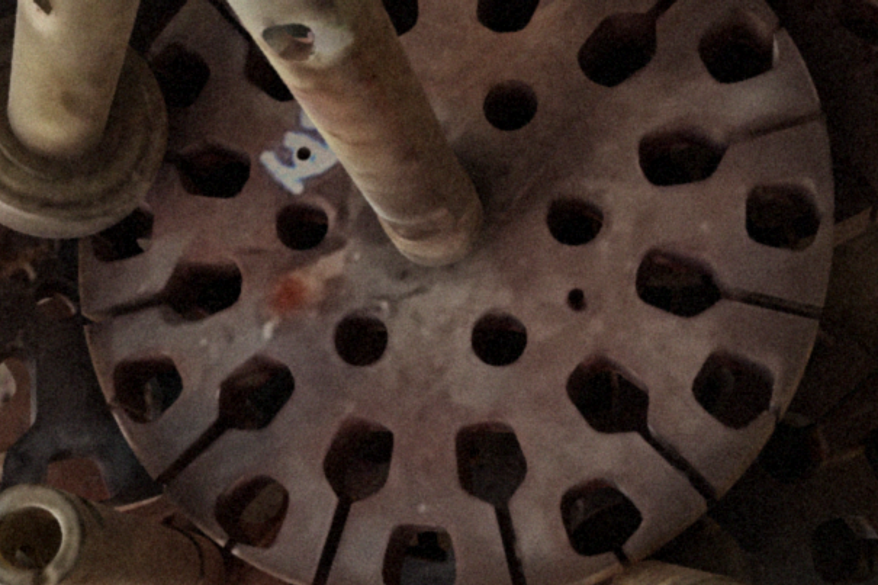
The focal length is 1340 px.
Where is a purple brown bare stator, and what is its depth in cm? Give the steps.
Location: (434, 254)
Edges: (81, 307), (822, 307)
Size in pixels = 822 − 81 = 741 px
Real size ≈ 13.5 cm
Depth = focal length × real size ÷ size in pixels = 1340 × 13.5 ÷ 741 = 24.4 cm
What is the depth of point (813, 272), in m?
0.226
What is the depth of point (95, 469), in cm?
29.4
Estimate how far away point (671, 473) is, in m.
0.224
